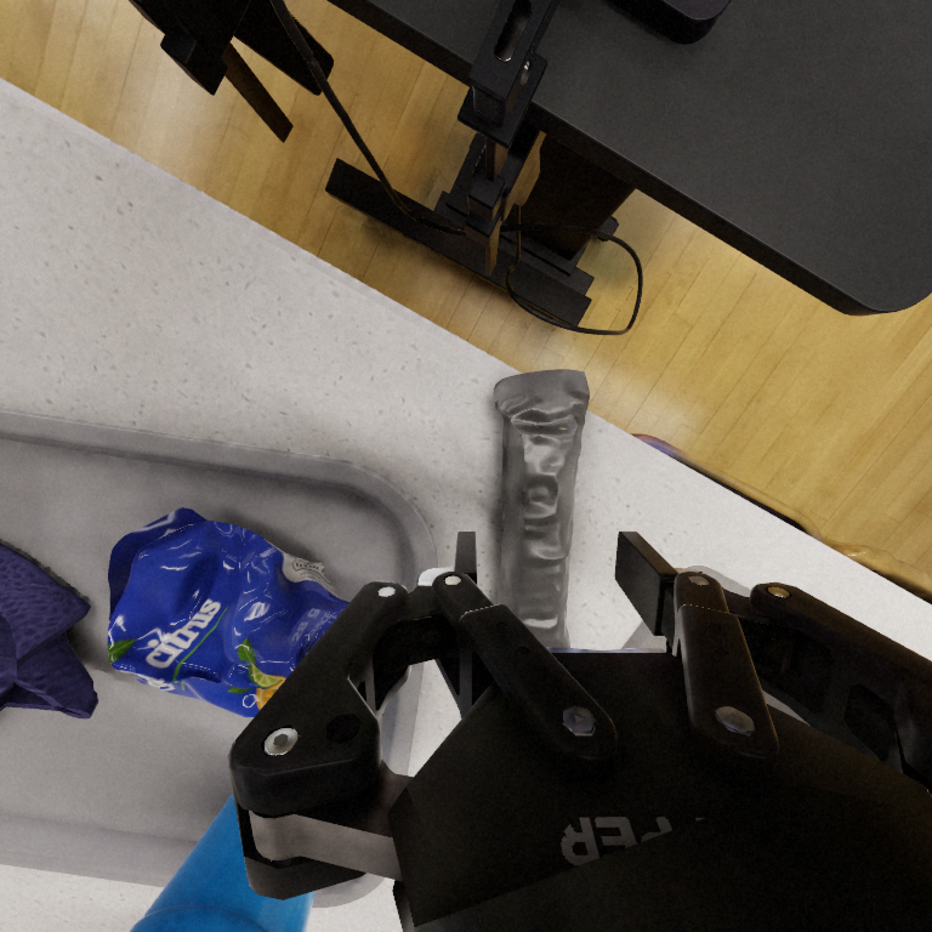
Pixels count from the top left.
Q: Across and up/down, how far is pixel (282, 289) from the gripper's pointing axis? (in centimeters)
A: To line the gripper up with pixel (282, 289) in its own frame, it should move 12.0 cm to the left and 10.9 cm up.
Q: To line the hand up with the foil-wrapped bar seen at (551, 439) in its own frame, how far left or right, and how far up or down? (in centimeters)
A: Move 0.8 cm to the right and 3.9 cm up.
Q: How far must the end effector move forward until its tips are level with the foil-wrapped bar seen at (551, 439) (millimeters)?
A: 35 mm in the pointing direction.
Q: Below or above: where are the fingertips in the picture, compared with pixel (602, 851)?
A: In the picture, the fingertips are above pixel (602, 851).
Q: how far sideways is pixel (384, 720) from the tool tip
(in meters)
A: My estimate is 0.081 m to the left.
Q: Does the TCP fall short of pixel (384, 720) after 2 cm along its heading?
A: yep
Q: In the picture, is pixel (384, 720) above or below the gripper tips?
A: Pixel (384, 720) appears below the gripper tips in the picture.
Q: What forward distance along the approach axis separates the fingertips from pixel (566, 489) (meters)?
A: About 0.039 m.
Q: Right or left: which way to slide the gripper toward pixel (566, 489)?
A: Easy: right.
